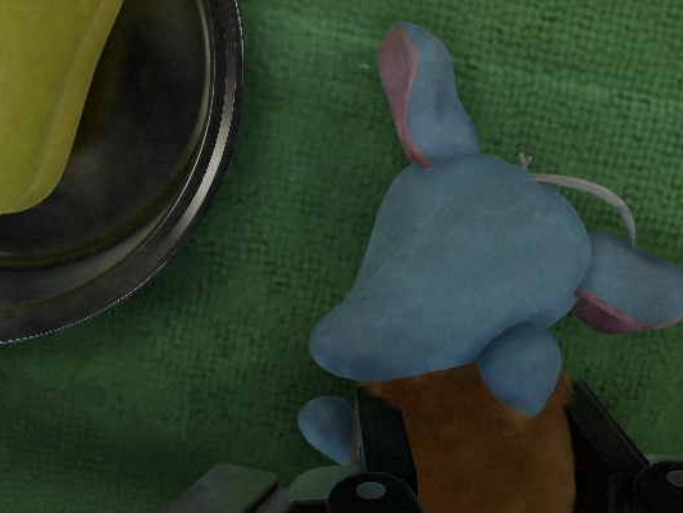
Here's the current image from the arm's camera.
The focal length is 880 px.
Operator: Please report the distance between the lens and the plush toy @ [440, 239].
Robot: 0.142 m.
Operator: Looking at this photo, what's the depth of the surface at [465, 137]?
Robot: 0.154 m.
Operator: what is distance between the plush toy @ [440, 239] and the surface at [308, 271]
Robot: 0.051 m.
